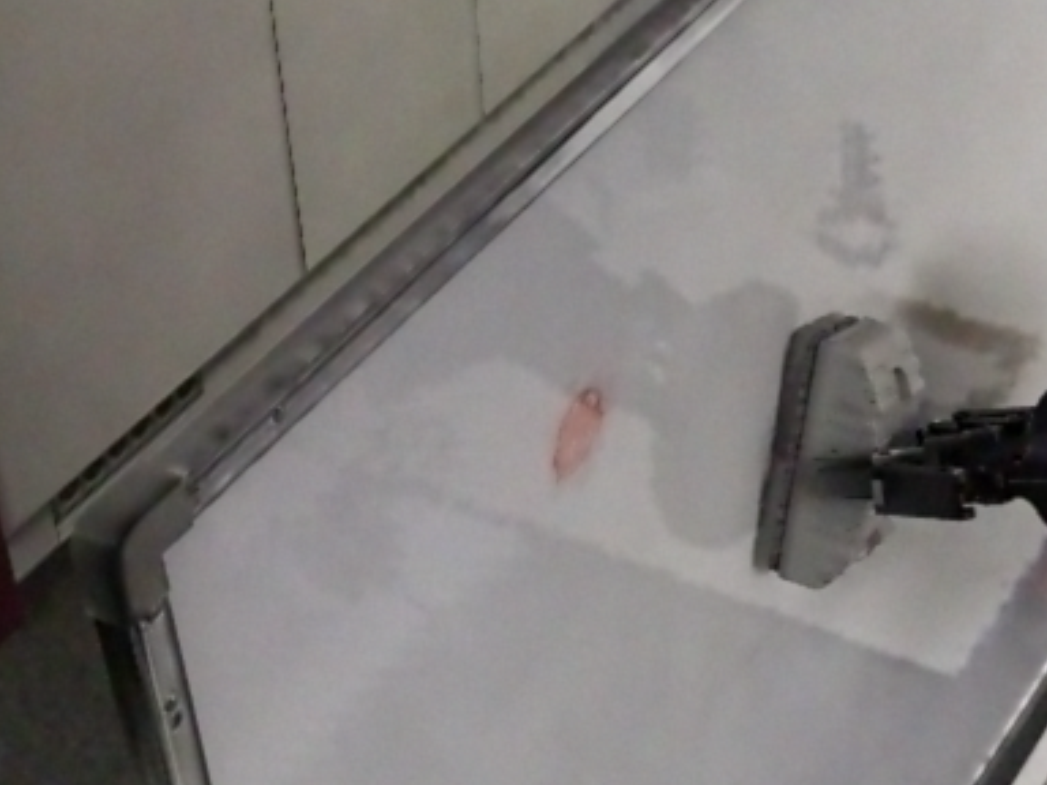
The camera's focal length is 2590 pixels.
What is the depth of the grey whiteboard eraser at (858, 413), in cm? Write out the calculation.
Physical span ~ 14.5 cm
Edges: (828, 585), (875, 319)
Span in pixels = sqrt((875 - 828)**2 + (585 - 319)**2) = 270 px
Depth = focal length * physical span / span in pixels = 2590 * 14.5 / 270 = 139.1 cm
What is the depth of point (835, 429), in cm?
136.5
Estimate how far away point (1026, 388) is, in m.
1.790
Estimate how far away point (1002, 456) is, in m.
1.324
